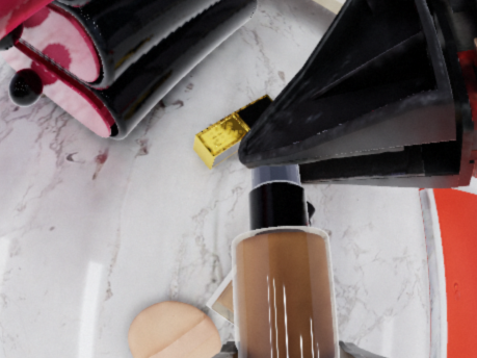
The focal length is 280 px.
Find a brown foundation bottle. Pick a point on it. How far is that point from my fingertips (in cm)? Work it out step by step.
Where the fingertips would meet: pixel (286, 339), depth: about 9.5 cm
Brown foundation bottle: pixel (277, 327), depth: about 7.6 cm
Ahead = object depth - fingertip depth = 7.6 - 9.5 = -1.9 cm
Right of the fingertips: about -0.4 cm
Down from the fingertips: about -1.6 cm
Straight-line distance = sqrt(ahead^2 + right^2 + down^2) = sqrt((-1.9)^2 + (-0.4)^2 + (-1.6)^2) = 2.5 cm
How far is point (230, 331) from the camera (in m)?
0.176
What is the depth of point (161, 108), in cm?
22.1
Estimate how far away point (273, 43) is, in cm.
29.3
